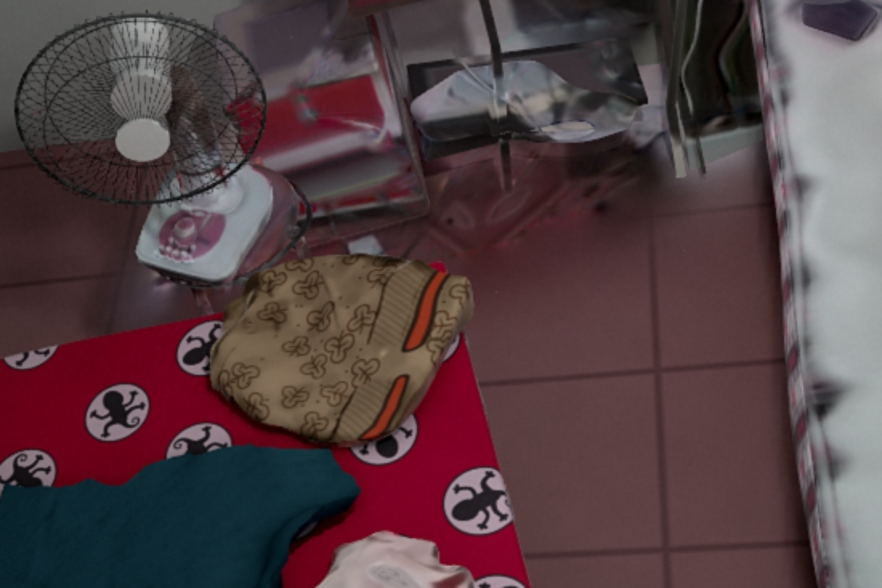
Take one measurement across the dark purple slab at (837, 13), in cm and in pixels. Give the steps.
Actual size ≈ 12.2 cm
Opposite edges: (806, 3), (870, 24)
Size in the image = √((870 - 806)² + (24 - 3)²) = 67 px
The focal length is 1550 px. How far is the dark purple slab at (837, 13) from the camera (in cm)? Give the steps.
Distance from the camera = focal length · actual size / size in the image = 1550 · 12.2 / 67 = 282.2 cm
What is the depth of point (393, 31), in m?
3.387
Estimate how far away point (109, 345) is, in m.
2.727
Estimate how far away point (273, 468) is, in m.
2.421
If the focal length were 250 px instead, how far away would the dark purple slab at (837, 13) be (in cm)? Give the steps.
Distance from the camera = focal length · actual size / size in the image = 250 · 12.2 / 67 = 45.5 cm
